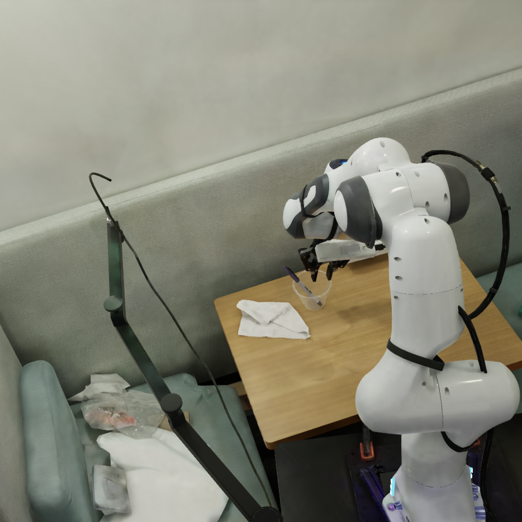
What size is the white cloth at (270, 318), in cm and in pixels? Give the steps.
True span ≈ 16.3 cm
Edge pixels: (242, 317), (303, 321)
Span in the image = √((303 - 242)² + (321 - 317)²) = 61 px
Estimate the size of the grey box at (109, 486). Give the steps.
True span ≈ 12.1 cm
Edge pixels: (107, 466), (113, 513)
Span in the image = √((113 - 107)² + (513 - 466)²) = 47 px
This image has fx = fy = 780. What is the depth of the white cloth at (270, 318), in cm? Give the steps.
Distance = focal length · true span / span in the image = 780 · 16.3 / 61 = 208.4 cm
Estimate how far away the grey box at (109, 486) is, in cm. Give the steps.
Distance = focal length · true span / span in the image = 780 · 12.1 / 47 = 200.8 cm
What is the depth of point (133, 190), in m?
2.00
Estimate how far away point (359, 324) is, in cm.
195.5
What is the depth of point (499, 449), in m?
1.58
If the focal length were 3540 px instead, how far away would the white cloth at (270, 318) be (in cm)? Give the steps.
Distance = focal length · true span / span in the image = 3540 · 16.3 / 61 = 945.9 cm
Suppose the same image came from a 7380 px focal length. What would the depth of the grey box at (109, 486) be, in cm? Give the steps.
Distance = focal length · true span / span in the image = 7380 · 12.1 / 47 = 1900.0 cm
